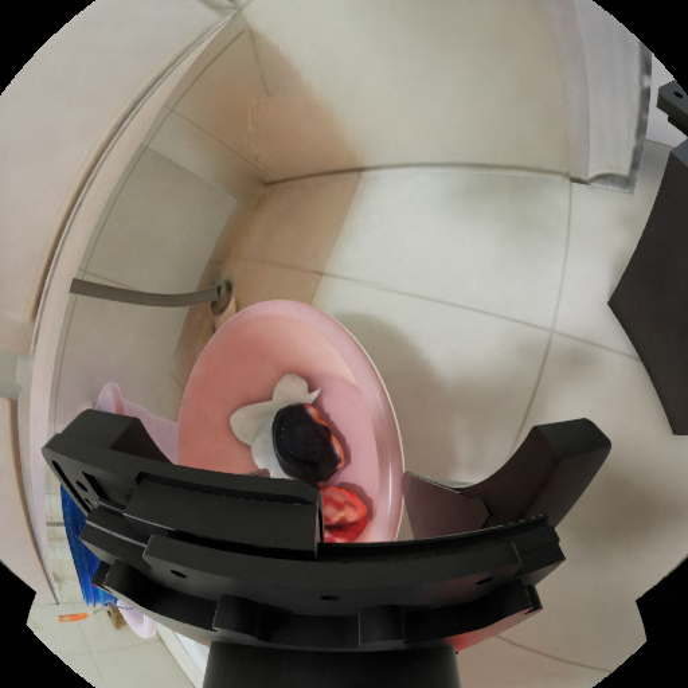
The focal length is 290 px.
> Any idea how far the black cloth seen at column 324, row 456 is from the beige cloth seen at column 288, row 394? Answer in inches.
3.6 inches
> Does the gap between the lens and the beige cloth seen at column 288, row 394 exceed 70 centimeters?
nope
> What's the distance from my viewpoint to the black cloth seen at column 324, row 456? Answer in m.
0.291 meters
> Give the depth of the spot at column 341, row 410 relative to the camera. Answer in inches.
13.2 inches
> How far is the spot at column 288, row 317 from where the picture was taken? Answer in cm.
25.7 centimeters
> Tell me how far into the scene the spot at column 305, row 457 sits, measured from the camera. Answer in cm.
29.1 centimeters
